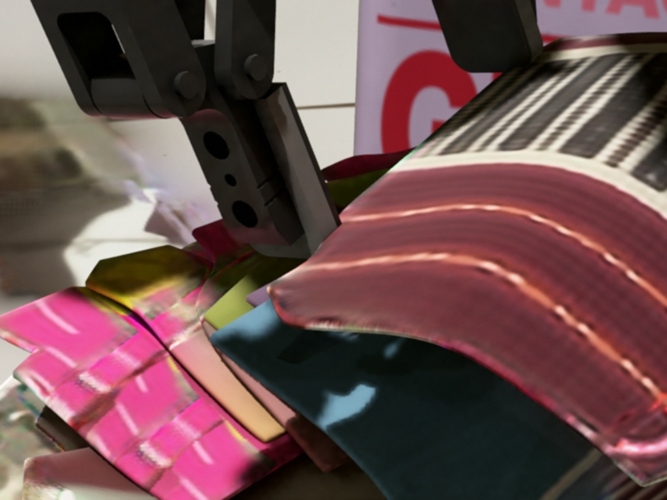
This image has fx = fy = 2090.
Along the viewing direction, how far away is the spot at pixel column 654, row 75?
438 mm
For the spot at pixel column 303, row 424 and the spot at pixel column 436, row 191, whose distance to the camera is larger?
the spot at pixel column 303, row 424
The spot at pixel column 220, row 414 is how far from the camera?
498 mm
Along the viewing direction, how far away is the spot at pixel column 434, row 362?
452 mm
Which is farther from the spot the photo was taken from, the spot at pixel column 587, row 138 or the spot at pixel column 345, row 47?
the spot at pixel column 345, row 47
